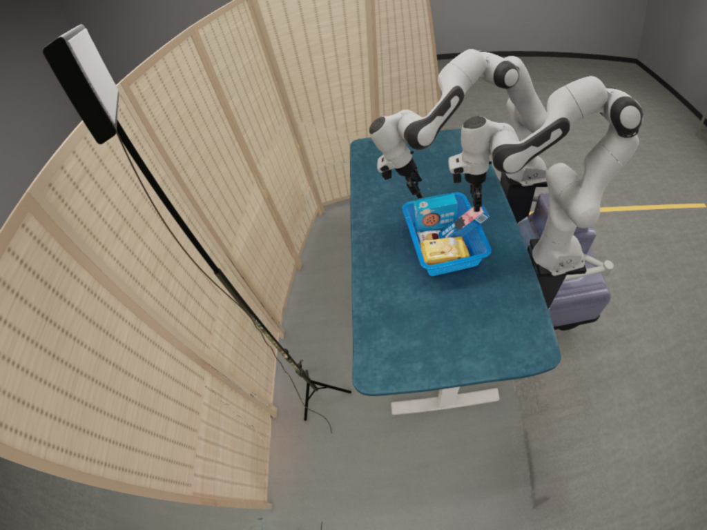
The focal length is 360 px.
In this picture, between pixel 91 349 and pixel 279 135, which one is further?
pixel 279 135

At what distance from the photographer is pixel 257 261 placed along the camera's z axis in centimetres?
187.5

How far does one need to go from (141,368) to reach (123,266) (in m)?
0.304

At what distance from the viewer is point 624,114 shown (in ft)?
2.386

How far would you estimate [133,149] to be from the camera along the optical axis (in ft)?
2.064

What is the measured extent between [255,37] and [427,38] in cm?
102.7

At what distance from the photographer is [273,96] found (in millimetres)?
1880

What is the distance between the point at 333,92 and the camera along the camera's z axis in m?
2.051

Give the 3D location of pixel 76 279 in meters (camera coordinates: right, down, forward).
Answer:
(-0.687, 0.035, 0.716)

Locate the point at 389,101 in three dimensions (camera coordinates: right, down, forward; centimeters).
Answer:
(23.0, -106.2, 217.8)

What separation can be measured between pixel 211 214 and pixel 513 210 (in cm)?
142.5

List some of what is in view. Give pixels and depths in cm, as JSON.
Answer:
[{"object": "lamp stand", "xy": [81, 57], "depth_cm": 39.9}]

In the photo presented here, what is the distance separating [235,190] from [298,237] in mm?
836

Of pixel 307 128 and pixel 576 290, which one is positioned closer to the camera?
pixel 576 290

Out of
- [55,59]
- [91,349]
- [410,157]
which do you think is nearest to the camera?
[55,59]

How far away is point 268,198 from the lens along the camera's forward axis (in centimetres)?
198.1

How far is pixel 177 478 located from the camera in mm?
961

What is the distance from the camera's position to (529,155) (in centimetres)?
90.9
